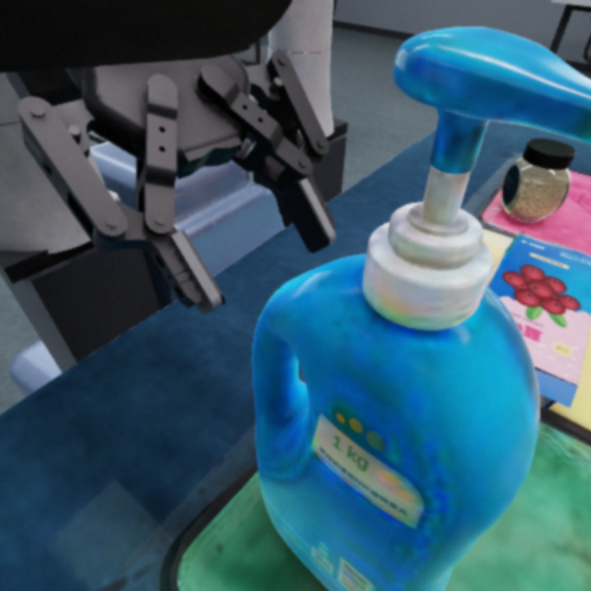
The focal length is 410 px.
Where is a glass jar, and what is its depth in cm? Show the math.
Pixel: (544, 196)
Edge pixels: (501, 184), (565, 199)
Size in pixels = sqrt((565 - 501)^2 + (199 - 184)^2) = 66 px
True size: about 9.4 cm
Depth = focal length * true size / size in pixels = 410 * 9.4 / 66 = 58.4 cm
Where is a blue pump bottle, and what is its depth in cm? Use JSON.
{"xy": [396, 446], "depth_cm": 12.4}
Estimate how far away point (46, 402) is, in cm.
35.4
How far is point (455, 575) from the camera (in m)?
0.272
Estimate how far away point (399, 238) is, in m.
0.108
